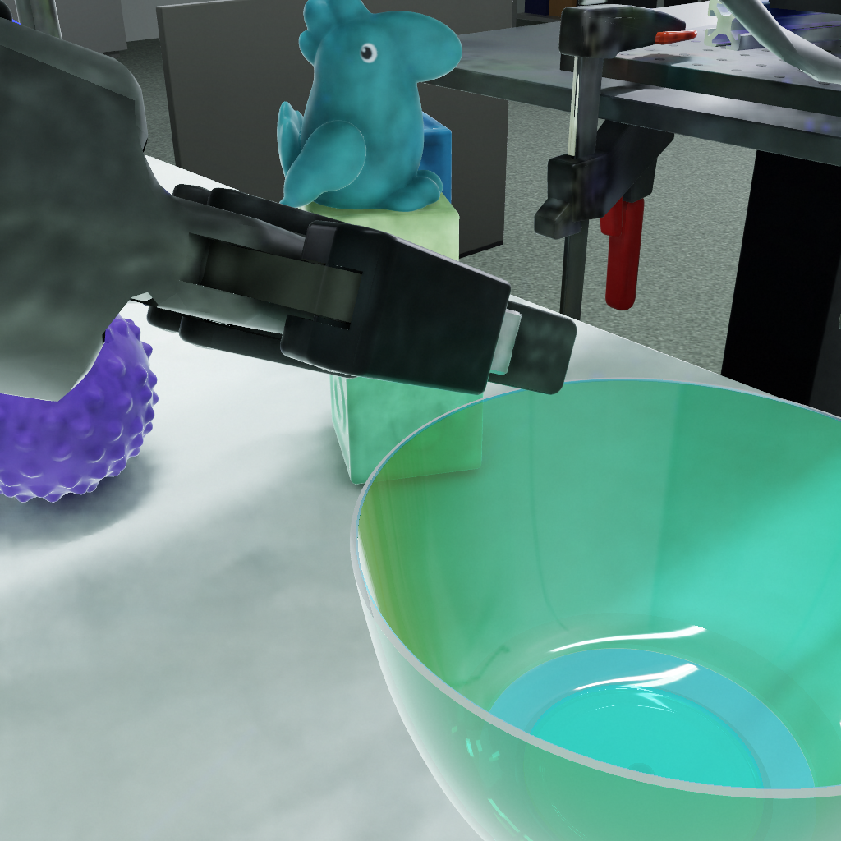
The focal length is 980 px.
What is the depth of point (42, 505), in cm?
38.3
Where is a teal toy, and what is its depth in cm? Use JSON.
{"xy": [369, 144], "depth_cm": 34.1}
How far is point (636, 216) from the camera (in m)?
0.608
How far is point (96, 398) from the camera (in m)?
0.347
